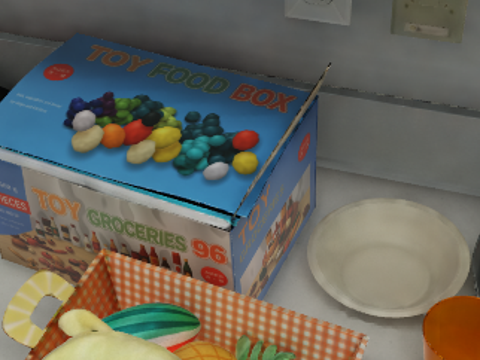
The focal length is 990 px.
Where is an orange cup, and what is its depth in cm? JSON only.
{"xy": [455, 345], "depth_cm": 92.7}
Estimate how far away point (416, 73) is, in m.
1.028
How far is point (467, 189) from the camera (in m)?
1.092
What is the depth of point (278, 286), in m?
1.020
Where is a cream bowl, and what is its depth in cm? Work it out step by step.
Pixel: (421, 256)
Edge pixels: (307, 257), (469, 257)
Size in the image = 469 - 307 = 162 px
Actual size ≈ 15.9 cm
Distance from the camera = focal length · actual size / size in the image = 990 · 15.9 / 162 = 97.2 cm
